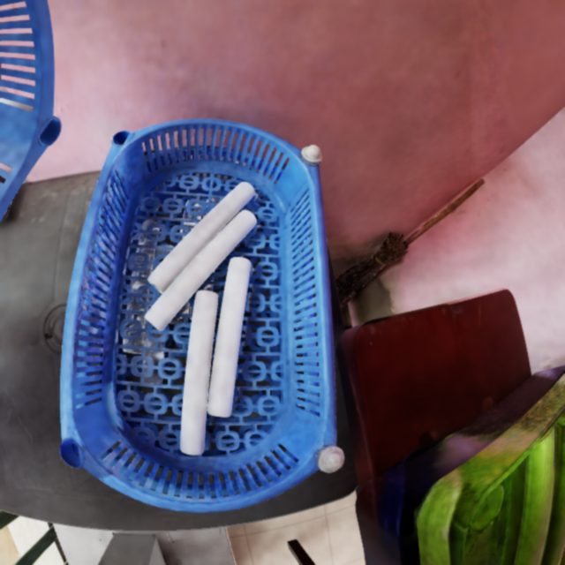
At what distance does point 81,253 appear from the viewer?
0.18 m

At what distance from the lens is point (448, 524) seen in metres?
0.12

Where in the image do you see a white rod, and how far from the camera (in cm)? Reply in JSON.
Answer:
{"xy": [215, 397], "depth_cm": 21.0}

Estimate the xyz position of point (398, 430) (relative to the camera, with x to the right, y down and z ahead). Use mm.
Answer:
(122, 155, 252)

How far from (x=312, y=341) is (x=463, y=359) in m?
0.23

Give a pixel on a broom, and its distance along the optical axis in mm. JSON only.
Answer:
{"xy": [350, 280], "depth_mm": 857}

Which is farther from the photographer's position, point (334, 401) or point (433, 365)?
point (433, 365)

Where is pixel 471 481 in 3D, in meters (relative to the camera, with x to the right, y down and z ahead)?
(0.138, 0.145, 0.137)

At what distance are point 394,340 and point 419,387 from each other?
6.5 cm

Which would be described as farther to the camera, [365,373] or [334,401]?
[365,373]

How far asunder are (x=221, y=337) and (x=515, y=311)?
483mm

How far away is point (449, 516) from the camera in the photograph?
12.1 centimetres

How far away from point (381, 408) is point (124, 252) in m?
0.30

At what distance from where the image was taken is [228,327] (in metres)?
0.23

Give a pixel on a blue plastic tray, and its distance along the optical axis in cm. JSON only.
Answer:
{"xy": [41, 128], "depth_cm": 11.0}

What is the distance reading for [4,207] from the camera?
0.368ft

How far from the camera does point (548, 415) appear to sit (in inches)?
6.80

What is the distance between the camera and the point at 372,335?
280mm

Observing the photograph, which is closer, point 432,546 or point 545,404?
point 432,546

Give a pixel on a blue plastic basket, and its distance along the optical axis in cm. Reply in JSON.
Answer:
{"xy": [320, 432], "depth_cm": 19.0}

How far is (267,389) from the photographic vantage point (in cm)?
24.3
